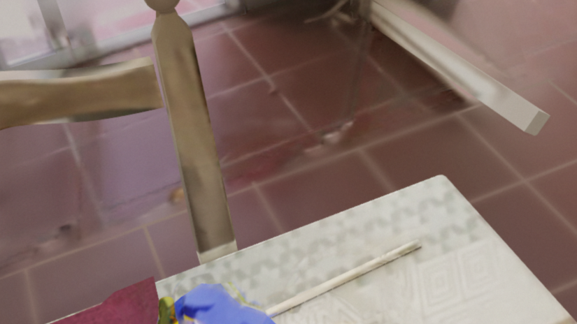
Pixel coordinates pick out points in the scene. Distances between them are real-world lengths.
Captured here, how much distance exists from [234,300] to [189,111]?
0.233m

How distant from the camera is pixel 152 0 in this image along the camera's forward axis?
0.800m

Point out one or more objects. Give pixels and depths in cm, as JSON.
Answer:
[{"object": "crumpled blue scrap", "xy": [208, 322], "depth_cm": 85.0}, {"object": "long pale stick", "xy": [347, 276], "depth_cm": 89.7}]

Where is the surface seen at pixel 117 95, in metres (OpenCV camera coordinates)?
(-0.201, -0.078, 0.861)

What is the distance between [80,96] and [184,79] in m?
0.122

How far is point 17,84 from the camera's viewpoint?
80.0cm

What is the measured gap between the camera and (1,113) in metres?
0.814

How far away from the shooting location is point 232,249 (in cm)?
102.0

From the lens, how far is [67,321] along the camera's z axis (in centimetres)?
89.2

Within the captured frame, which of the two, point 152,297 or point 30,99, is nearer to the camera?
point 30,99

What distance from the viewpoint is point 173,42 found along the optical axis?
83.8 cm

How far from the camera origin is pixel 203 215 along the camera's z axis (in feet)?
3.187

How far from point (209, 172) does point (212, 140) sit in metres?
0.047

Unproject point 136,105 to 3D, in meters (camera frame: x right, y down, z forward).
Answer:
(-0.182, -0.068, 0.880)

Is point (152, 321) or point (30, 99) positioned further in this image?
point (152, 321)

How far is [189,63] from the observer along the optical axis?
0.859 m

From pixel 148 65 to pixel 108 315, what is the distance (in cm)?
30.7

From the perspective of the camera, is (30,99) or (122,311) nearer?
(30,99)
